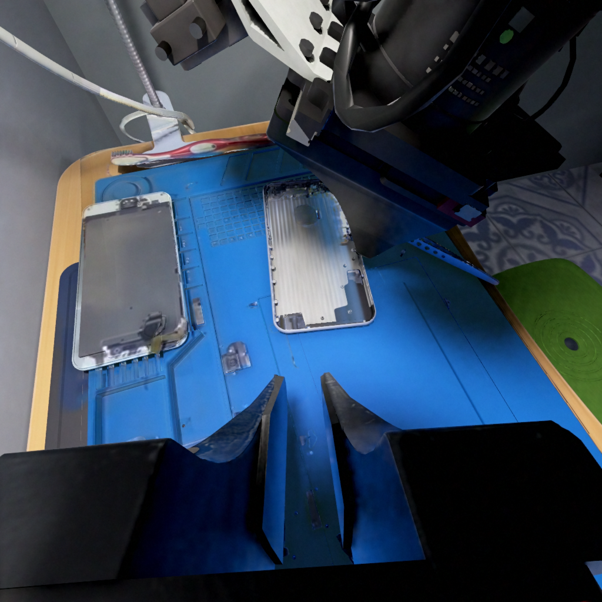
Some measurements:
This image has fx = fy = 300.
the gooseneck lamp at (156, 97) depth value	31.1 cm.
camera depth of the phone screen assembly at (136, 258)	23.9 cm.
estimated depth of pixel (246, 179)	30.5 cm.
pixel (307, 485) depth value	17.9 cm.
pixel (392, 123) vs pixel (437, 434) depth delta	4.2 cm.
depth reading for pixel (267, 281)	24.7 cm.
